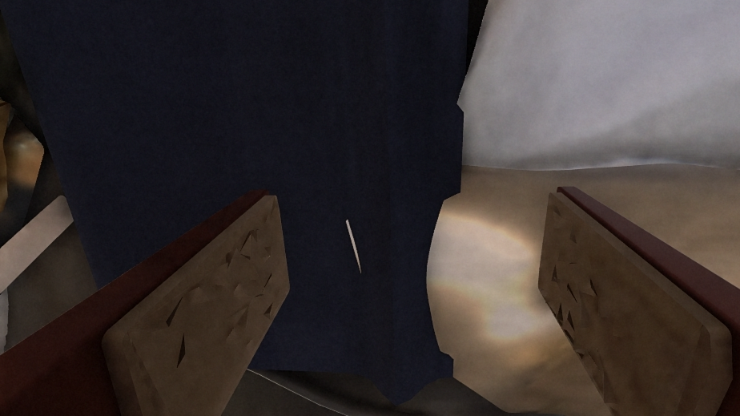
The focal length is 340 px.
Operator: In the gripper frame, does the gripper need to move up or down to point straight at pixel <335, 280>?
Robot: Down
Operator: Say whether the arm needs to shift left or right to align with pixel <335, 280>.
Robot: Left
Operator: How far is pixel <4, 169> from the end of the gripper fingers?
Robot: Around 14.5 cm
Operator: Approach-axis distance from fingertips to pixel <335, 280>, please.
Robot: Around 3.9 cm
